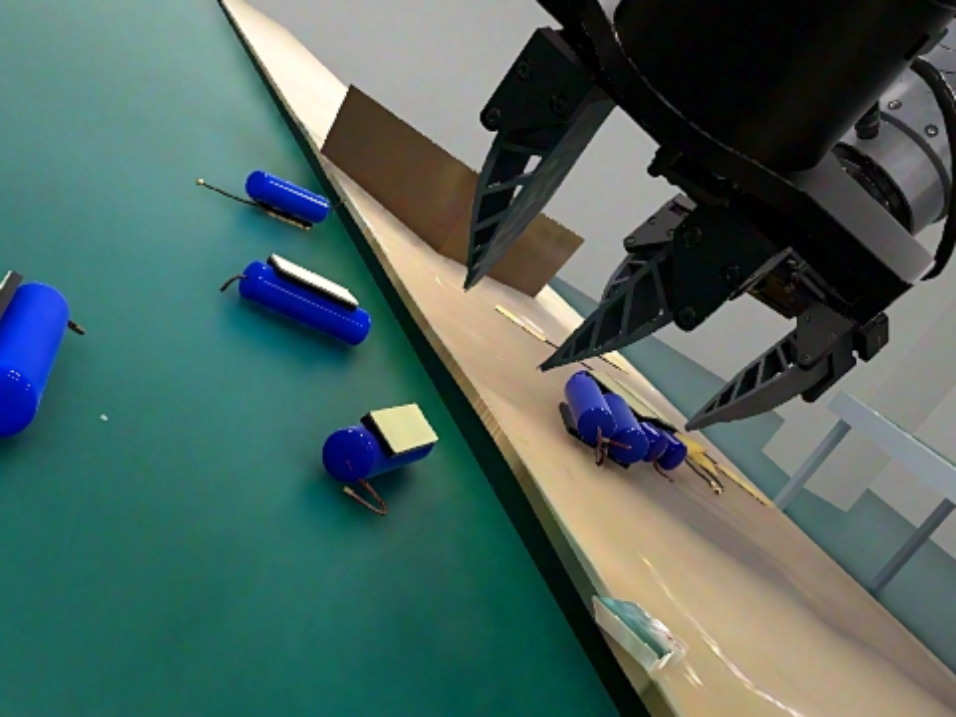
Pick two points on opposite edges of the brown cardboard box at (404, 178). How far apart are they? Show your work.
Real size ≈ 6.8 cm
Edge pixels: (384, 209), (431, 140)
Apparent size = sqrt((431 - 384)^2 + (209 - 140)^2) = 83 px
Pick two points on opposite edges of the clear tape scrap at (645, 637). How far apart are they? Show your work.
Real size ≈ 2.9 cm
Edge pixels: (602, 597), (674, 664)
Apparent size = sqrt((674 - 602)^2 + (664 - 597)^2) = 98 px
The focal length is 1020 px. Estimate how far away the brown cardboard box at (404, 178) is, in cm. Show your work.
Distance = focal length * real size / apparent size = 1020 * 6.8 / 83 = 83.6 cm
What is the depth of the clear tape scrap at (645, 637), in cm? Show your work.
Distance = focal length * real size / apparent size = 1020 * 2.9 / 98 = 30.2 cm
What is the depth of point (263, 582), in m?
0.25
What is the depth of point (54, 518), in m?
0.22
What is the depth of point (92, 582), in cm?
21.0
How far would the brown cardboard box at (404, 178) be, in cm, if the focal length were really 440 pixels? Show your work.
Distance = focal length * real size / apparent size = 440 * 6.8 / 83 = 36.0 cm
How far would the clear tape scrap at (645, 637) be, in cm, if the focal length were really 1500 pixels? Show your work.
Distance = focal length * real size / apparent size = 1500 * 2.9 / 98 = 44.4 cm
